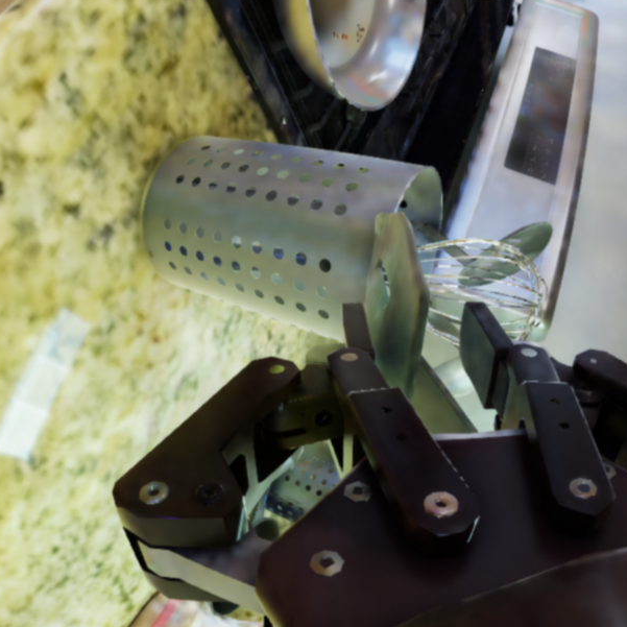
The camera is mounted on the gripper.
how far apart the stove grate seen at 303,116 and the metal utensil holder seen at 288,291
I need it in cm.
24.0cm
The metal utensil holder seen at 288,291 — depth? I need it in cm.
27.3cm
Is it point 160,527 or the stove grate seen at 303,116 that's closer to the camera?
point 160,527
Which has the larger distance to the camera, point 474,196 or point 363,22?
point 474,196
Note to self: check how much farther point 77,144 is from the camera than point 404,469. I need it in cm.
18.0cm
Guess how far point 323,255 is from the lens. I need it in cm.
25.2cm
